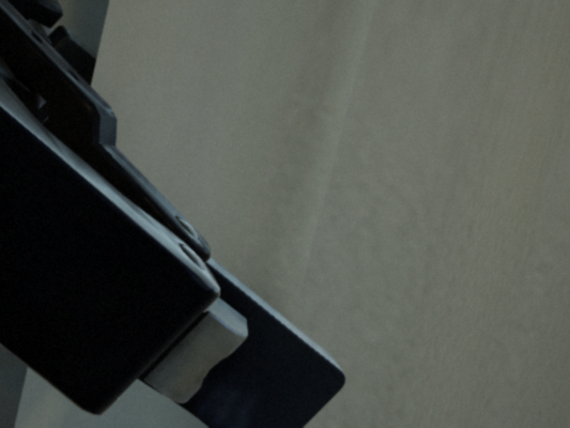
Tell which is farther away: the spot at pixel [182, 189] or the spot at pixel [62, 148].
That would be the spot at pixel [182, 189].
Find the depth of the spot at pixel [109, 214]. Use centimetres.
The depth is 34.8 cm.
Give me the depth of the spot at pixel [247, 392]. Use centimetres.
Roughly 40.0 cm.
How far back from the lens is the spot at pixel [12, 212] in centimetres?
Somewhere near 34.4 cm.
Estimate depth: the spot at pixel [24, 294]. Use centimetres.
I'd estimate 34.9 cm.
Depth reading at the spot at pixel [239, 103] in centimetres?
Somewhere near 41.1 cm.
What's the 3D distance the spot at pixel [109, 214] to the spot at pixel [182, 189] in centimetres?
Straight line: 7.3 cm.
